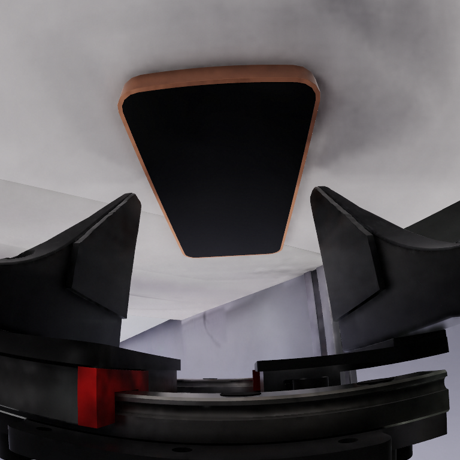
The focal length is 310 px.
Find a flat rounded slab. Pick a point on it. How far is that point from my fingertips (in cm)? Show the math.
Where the fingertips would meet: pixel (223, 185), depth ≈ 14.2 cm
Flat rounded slab: pixel (185, 134), depth ≈ 11.7 cm
Forward = object depth - fingertip depth = 11.7 - 14.2 = -2.5 cm
Right of the fingertips ≈ -1.4 cm
Down from the fingertips ≈ -1.7 cm
Total distance = √(forward² + right² + down²) = √((-2.5)² + (-1.4)² + (-1.7)²) = 3.3 cm
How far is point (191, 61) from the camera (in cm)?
9.5
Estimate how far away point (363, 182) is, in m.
0.171
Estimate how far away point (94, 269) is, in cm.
10.1
